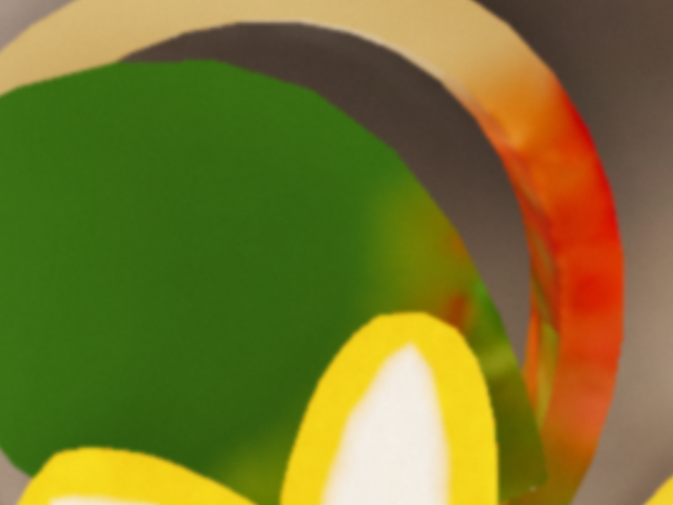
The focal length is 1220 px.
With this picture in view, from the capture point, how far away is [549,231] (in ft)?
0.425

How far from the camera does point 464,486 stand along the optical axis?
116mm

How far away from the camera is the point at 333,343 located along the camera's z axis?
0.415ft

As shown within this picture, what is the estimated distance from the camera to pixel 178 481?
123mm

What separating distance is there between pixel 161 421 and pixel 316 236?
0.083 ft

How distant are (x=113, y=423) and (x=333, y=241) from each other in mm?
30

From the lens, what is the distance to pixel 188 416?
0.127 m

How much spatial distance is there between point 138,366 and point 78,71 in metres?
0.030

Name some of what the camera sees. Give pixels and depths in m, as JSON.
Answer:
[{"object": "tape roll", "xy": [564, 363], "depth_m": 0.132}]

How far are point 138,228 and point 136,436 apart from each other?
22mm

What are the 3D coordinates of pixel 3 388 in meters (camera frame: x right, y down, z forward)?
(-0.034, 0.014, 0.124)

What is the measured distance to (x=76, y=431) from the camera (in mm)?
126

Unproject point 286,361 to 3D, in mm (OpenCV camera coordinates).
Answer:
(-5, 11, 126)

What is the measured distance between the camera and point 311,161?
0.399 feet

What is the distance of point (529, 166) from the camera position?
0.127 metres
